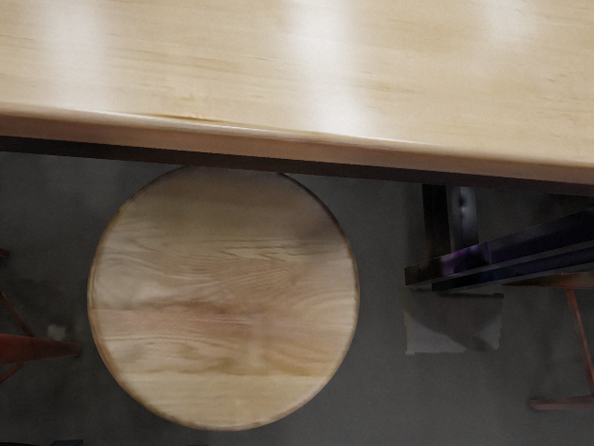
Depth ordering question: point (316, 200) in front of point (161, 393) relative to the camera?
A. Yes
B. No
B
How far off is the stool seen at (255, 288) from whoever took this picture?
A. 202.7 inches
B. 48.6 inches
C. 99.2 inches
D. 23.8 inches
D
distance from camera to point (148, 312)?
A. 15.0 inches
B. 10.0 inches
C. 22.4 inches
C
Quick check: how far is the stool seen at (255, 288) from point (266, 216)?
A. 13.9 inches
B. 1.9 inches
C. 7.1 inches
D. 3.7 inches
D
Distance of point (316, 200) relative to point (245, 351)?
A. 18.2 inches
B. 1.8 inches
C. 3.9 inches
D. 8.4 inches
D
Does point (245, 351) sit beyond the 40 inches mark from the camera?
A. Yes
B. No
B
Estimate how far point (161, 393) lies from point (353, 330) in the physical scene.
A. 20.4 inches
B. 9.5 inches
B
